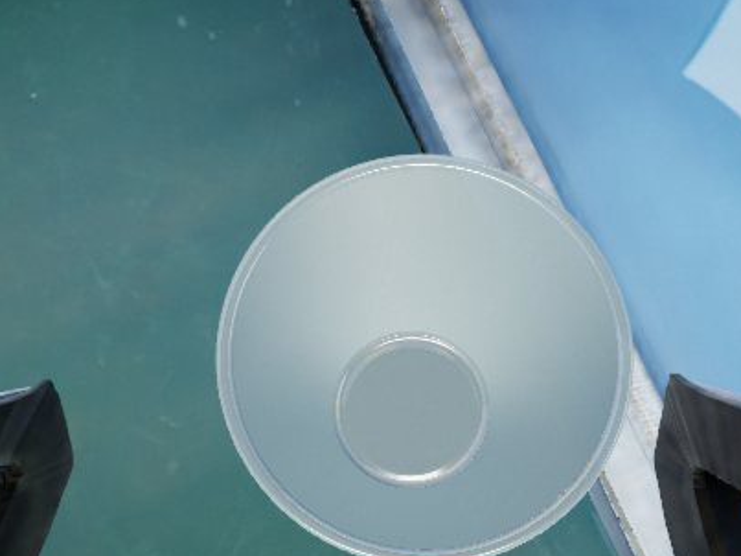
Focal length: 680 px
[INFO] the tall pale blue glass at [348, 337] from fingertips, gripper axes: Left 1.4 centimeters, down 4.4 centimeters, forward 12.9 centimeters
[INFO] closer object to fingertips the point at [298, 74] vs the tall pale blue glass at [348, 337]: The tall pale blue glass
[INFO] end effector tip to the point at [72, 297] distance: 21.6 centimeters
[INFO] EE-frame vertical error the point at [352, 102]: Up 2.6 centimeters
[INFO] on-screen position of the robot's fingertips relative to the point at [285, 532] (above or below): Above
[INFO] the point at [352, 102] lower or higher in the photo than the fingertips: Higher
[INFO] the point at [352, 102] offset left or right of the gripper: Left 1.7 centimeters
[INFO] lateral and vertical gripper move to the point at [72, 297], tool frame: Left 12.9 centimeters, down 4.3 centimeters
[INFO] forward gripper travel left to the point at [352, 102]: 22.0 centimeters
